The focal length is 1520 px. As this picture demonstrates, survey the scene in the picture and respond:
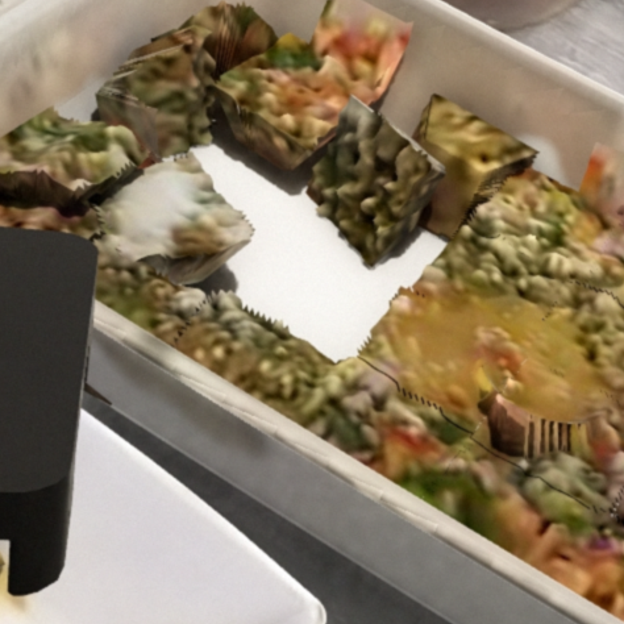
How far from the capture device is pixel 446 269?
0.448 metres

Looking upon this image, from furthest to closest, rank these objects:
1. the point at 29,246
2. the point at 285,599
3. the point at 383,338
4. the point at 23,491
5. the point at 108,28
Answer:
the point at 108,28 > the point at 383,338 > the point at 285,599 > the point at 29,246 > the point at 23,491

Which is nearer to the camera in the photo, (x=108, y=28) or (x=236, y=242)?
(x=236, y=242)

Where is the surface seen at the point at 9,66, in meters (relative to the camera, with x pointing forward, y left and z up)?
(0.437, 0.087, 0.071)

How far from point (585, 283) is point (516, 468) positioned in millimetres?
82

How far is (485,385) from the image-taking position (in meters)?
0.411

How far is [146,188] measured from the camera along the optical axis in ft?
1.450

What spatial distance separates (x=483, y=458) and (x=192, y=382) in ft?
0.286

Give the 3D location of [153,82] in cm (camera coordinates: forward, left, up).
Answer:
(47.0, 4.9, 7.1)

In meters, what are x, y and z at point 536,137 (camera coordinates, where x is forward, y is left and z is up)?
(0.486, -0.072, 0.056)

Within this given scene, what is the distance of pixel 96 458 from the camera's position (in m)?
0.351

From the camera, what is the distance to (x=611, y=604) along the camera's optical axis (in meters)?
0.378

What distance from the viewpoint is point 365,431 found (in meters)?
0.396

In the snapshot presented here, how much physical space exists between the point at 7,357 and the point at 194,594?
175mm

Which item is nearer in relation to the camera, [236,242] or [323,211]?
[236,242]

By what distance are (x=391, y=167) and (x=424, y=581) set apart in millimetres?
142

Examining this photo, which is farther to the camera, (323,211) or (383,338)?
(323,211)

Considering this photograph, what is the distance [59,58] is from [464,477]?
177mm

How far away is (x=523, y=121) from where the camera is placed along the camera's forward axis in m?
0.486

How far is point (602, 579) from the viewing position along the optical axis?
0.379 m

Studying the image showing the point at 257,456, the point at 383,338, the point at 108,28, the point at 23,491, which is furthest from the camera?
the point at 108,28

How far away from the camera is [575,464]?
0.403 metres

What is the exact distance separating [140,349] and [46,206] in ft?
0.287
